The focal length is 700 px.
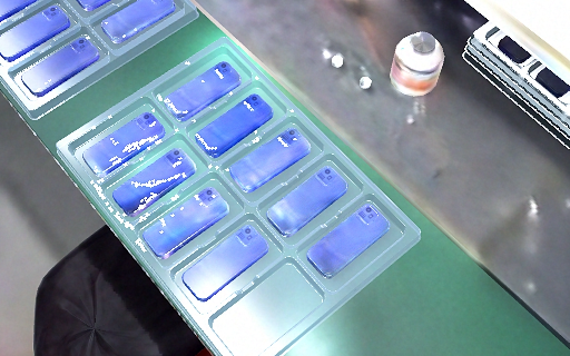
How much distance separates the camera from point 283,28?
1.19 metres

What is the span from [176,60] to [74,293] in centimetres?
46.8

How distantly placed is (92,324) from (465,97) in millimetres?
759

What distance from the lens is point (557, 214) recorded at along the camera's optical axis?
3.368 feet

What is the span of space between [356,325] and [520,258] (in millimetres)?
254

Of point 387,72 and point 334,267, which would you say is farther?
point 387,72

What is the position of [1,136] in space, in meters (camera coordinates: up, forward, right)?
(0.118, 1.968, -0.800)

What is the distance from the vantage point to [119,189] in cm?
104.5

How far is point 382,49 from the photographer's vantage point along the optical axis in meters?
1.17

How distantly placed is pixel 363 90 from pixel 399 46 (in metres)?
0.09

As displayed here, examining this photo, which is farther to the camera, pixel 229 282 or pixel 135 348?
pixel 135 348

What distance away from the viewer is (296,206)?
103.2cm

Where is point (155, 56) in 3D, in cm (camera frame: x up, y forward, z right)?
(20.6, 117.9, -21.9)

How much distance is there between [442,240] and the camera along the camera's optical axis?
3.356ft

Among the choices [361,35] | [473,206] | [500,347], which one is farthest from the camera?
[361,35]

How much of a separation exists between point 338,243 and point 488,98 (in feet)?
1.16

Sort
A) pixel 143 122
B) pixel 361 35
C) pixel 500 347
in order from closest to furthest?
pixel 500 347
pixel 143 122
pixel 361 35

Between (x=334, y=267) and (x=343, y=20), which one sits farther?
(x=343, y=20)

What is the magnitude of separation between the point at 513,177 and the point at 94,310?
0.76 metres

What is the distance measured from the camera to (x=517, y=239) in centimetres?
100.8

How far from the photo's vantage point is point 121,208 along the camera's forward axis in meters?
1.03

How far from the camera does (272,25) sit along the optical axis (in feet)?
3.91

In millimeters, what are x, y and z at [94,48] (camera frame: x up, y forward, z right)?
(217, 1167, -320)
